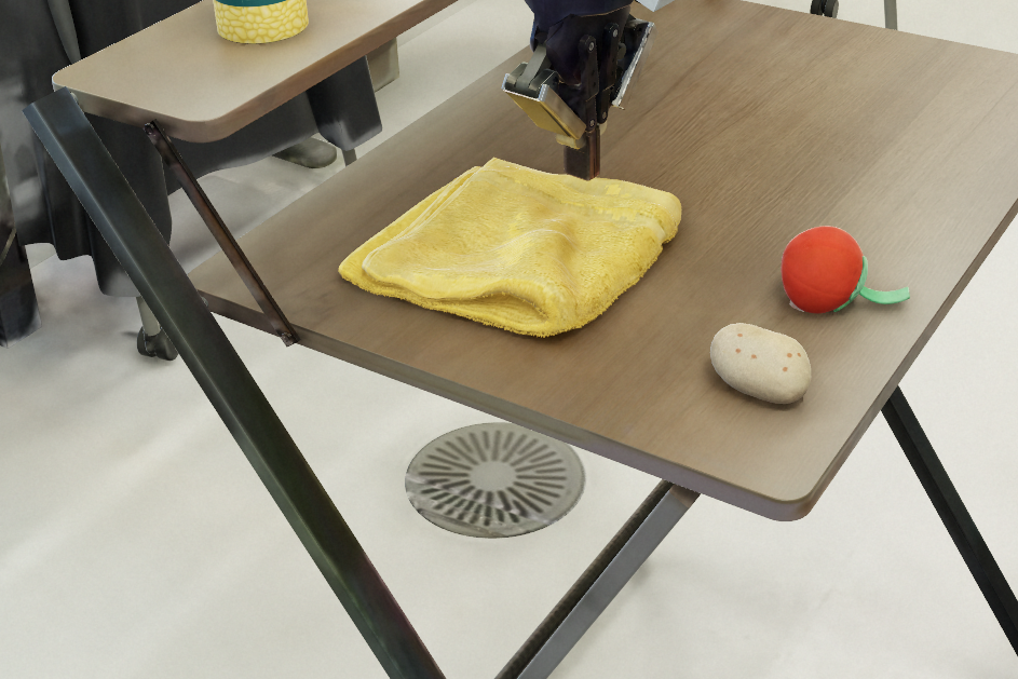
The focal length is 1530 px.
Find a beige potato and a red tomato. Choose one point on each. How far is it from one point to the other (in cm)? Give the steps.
Beige potato: pixel (733, 351), depth ≈ 88.6 cm
Red tomato: pixel (831, 261), depth ≈ 94.1 cm
Gap in the image plane ≈ 8.6 cm
Depth gap = 94.1 - 88.6 = 5.5 cm
Total distance = sqrt(gap in the image plane^2 + depth gap^2) = sqrt(8.6^2 + 5.5^2) = 10.2 cm
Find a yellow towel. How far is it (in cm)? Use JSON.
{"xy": [539, 281], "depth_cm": 94.0}
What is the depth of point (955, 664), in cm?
164.9
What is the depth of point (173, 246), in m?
2.48
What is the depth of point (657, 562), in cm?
180.0
